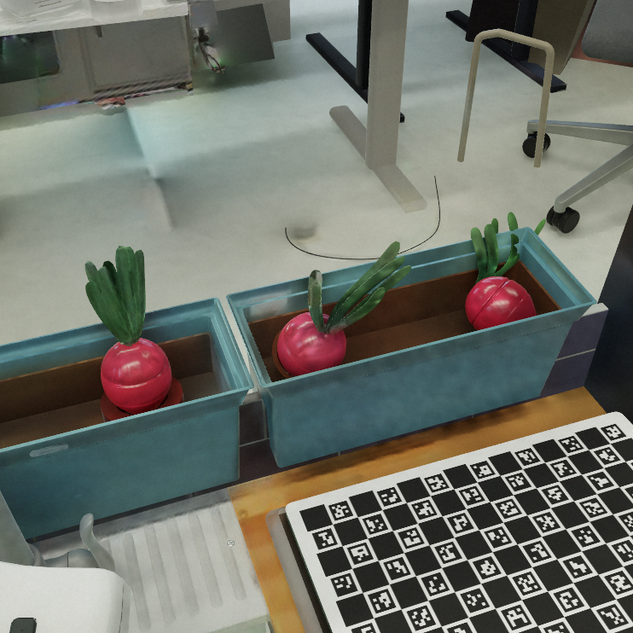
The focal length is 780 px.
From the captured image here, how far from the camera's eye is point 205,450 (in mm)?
566

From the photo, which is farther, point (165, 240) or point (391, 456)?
point (165, 240)

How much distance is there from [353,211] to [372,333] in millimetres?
1372

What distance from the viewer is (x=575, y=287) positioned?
60.7cm

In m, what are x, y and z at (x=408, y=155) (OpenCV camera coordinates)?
(0.256, -0.449, 2.202)

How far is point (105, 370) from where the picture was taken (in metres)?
0.537

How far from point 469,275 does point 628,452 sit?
19.0 cm

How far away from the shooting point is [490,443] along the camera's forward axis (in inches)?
27.55

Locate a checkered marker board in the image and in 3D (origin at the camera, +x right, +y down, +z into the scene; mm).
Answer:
[547, 582], at (160, 184, 550)

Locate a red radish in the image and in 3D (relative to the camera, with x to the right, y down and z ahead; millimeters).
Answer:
(301, 337), at (-11, 15, 553)

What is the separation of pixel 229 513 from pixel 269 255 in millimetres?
1255

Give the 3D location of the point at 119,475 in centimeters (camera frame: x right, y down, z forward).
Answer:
(-14.0, 11.3, 55.1)

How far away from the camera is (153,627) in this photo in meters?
0.569

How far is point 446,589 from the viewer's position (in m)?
0.546

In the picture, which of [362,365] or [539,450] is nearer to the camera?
[362,365]

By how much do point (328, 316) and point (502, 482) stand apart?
7.66 inches

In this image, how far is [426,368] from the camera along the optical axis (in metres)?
0.584

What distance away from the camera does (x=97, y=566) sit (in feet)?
1.788
